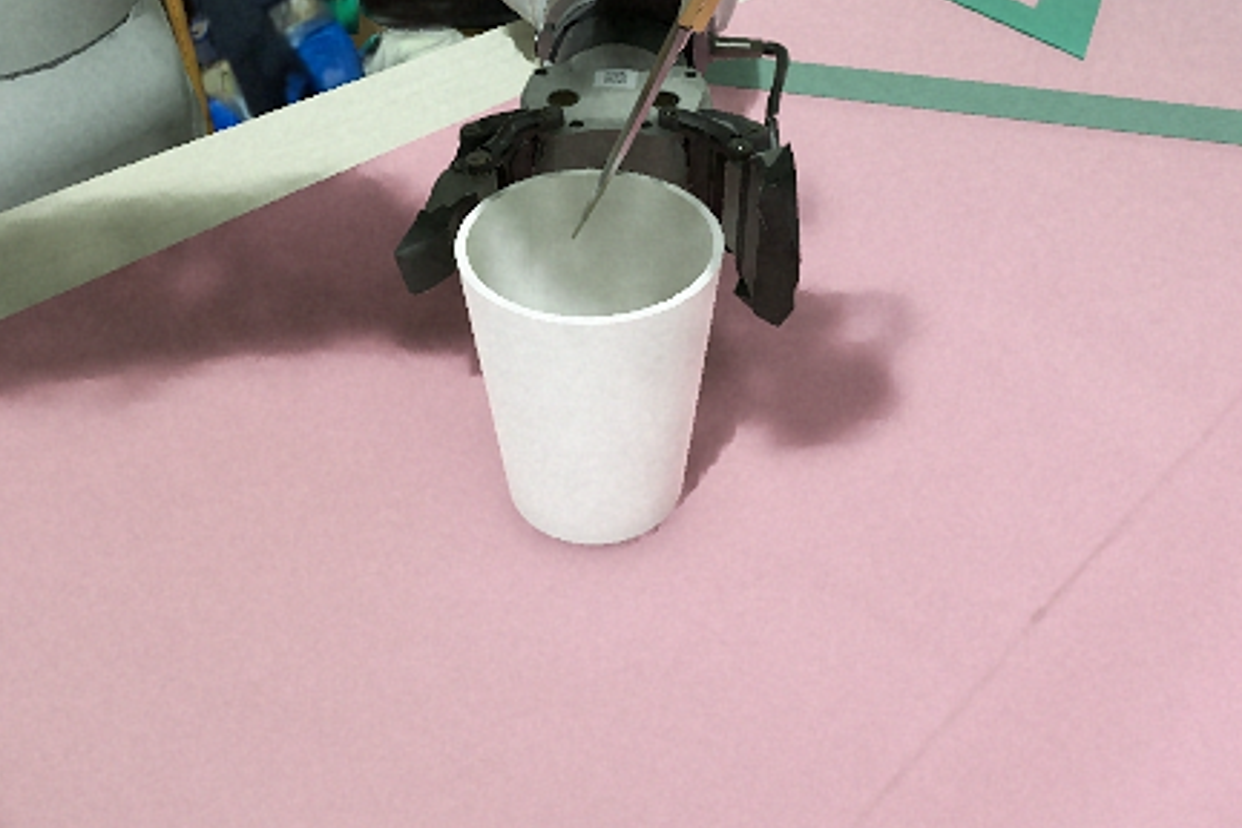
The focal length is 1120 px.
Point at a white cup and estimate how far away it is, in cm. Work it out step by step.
Pixel: (576, 472)
Opposite edges: (474, 335), (701, 374)
Span in the image = sqrt((701 - 474)**2 + (374 - 335)**2) = 230 px
True span ~ 7.3 cm
Distance = focal length * true span / span in the image = 1120 * 7.3 / 230 = 35.5 cm
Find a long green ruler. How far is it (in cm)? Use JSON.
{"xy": [1047, 104], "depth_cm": 64.0}
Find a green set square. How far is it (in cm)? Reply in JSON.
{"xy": [1076, 15], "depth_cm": 73.5}
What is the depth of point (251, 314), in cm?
49.3
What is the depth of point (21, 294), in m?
0.509
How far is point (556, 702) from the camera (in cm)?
34.6
